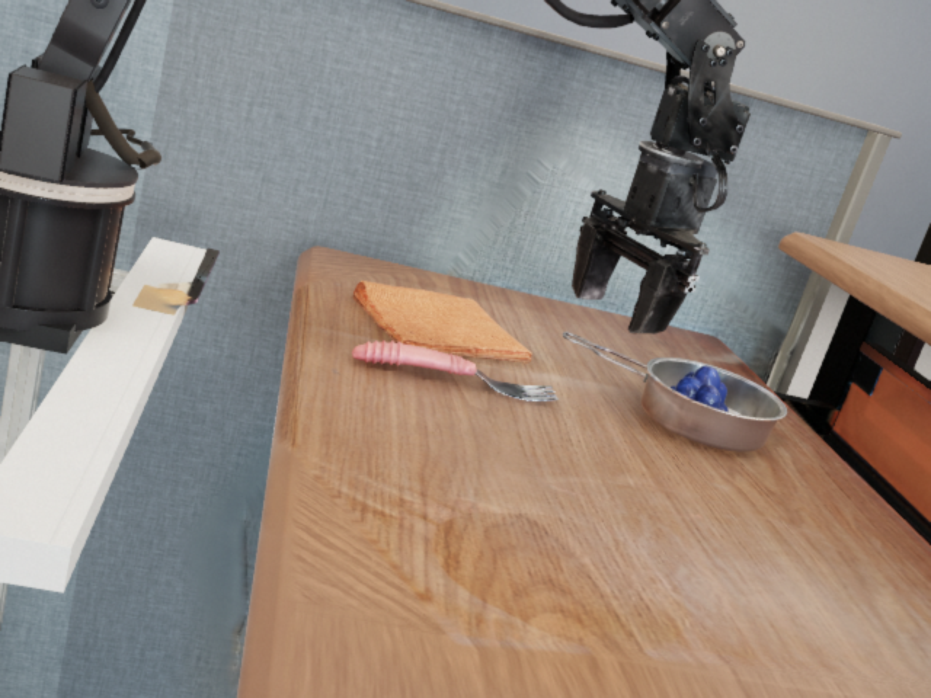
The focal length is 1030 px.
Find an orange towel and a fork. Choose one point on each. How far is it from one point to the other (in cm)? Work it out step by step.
Orange towel: at (431, 317), depth ≈ 76.7 cm
Fork: at (361, 354), depth ≈ 65.6 cm
Offset across the image ≈ 4.8 cm
Depth offset = 76.7 − 65.6 = 11.1 cm
Straight-line distance = √(offset across the image² + depth offset²) = √(4.8² + 11.1²) = 12.1 cm
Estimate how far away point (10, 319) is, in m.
0.540
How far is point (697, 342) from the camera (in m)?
0.934
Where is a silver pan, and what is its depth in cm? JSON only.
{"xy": [682, 419], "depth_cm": 68.2}
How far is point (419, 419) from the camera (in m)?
0.602
